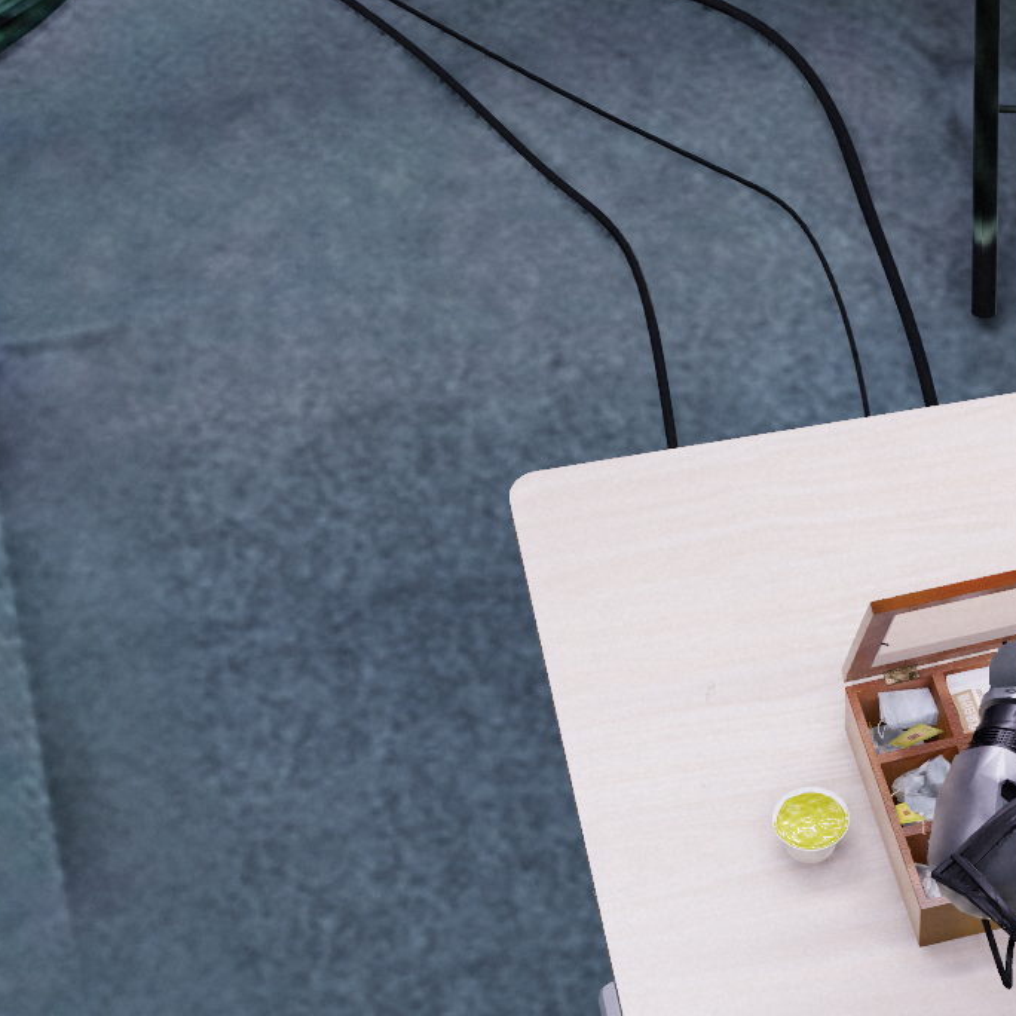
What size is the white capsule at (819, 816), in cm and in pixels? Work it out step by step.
Real size ≈ 5.4 cm
Edge pixels: (783, 842), (843, 800)
Size in the image = √((843 - 783)² + (842 - 800)²) = 73 px
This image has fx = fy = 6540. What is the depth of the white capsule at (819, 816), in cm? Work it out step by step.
Depth = focal length · real size / size in the image = 6540 · 5.4 / 73 = 483.8 cm
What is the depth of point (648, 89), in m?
5.80
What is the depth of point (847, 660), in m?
4.56
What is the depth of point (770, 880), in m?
4.56
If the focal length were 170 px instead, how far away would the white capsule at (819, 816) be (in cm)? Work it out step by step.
Depth = focal length · real size / size in the image = 170 · 5.4 / 73 = 12.6 cm
